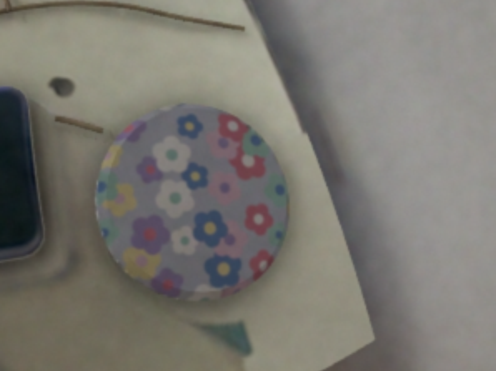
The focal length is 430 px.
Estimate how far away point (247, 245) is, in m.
0.193
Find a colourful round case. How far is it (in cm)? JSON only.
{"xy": [178, 203], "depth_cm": 18.8}
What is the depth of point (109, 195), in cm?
18.0
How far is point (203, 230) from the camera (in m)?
0.189
